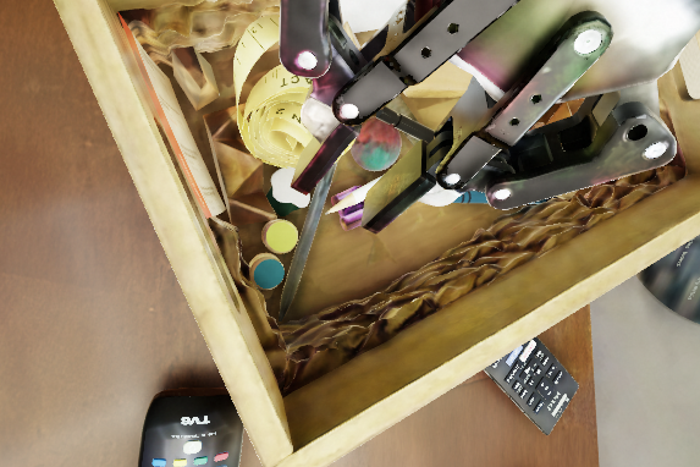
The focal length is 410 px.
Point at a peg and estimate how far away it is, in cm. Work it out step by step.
Position in the image: (286, 240)
Endpoints: (261, 236), (297, 236)
Size in pixels = 297 − 261 = 36 px
Physical size ≈ 1.9 cm
Depth = focal length × physical size / size in pixels = 410 × 1.9 / 36 = 21.6 cm
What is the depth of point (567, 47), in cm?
10.2
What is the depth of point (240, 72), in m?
0.192
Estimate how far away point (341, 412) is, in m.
0.154
